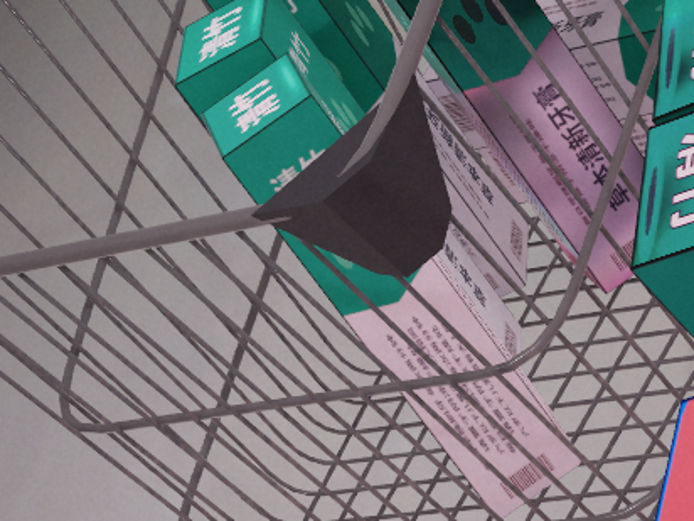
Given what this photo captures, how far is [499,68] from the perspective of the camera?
5.001ft

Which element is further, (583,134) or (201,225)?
(583,134)

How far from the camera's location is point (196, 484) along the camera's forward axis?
62.39 inches

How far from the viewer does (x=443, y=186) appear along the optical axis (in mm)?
1285

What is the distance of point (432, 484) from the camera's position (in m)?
1.557

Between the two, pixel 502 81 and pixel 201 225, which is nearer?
pixel 201 225

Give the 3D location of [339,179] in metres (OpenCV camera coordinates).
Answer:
(-0.003, -0.030, 1.263)

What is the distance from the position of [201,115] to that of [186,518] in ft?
0.656

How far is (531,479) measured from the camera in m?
1.497

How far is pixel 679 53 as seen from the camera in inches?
36.91

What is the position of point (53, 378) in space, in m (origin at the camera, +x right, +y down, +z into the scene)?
(-0.127, 0.051, 1.465)

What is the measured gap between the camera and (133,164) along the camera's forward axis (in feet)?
5.229

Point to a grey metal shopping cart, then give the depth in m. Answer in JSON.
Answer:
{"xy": [363, 194], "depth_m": 1.264}

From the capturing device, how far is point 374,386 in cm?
138.3

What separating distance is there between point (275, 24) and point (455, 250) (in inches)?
5.98

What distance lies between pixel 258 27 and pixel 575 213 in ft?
0.590

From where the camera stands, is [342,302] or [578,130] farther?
[578,130]
